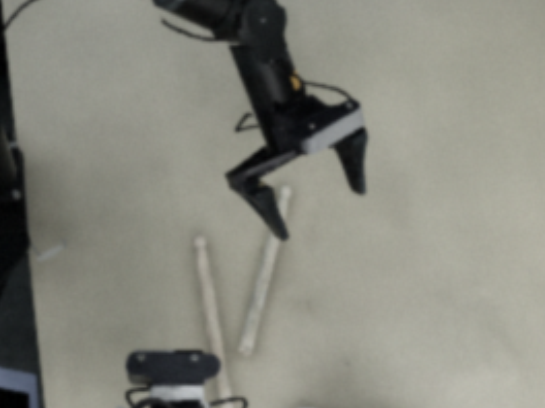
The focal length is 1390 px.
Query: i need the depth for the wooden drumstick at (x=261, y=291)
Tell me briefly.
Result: It's 5.1 ft away.
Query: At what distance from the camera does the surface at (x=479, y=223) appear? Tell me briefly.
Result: Roughly 5.3 ft.
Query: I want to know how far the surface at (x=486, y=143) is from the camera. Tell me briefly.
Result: Around 5.5 ft.
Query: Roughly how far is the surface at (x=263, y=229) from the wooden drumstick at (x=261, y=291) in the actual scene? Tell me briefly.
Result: Estimated: 0.3 ft.
